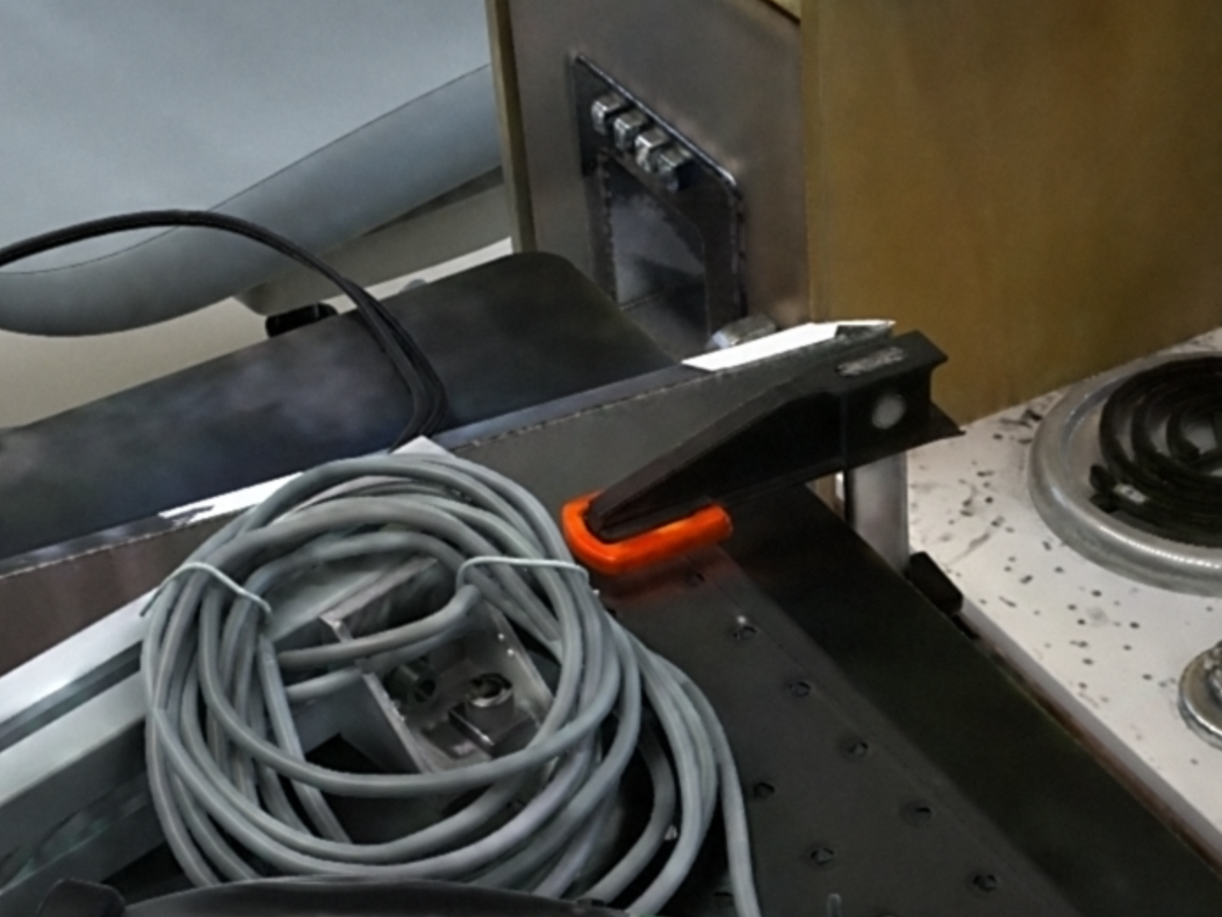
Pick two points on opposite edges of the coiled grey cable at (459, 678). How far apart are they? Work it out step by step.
True size ~ 12.6 cm
Opposite edges: (140, 660), (684, 692)
Size in the image = sqrt((684 - 140)**2 + (692 - 660)**2) = 545 px
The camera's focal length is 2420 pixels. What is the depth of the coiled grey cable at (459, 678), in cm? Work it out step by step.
Depth = focal length * true size / size in the image = 2420 * 12.6 / 545 = 55.9 cm
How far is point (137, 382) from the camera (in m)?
2.046
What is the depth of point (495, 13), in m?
1.045
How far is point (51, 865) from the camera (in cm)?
55.0
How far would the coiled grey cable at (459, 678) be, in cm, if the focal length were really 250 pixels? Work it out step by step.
Depth = focal length * true size / size in the image = 250 * 12.6 / 545 = 5.8 cm
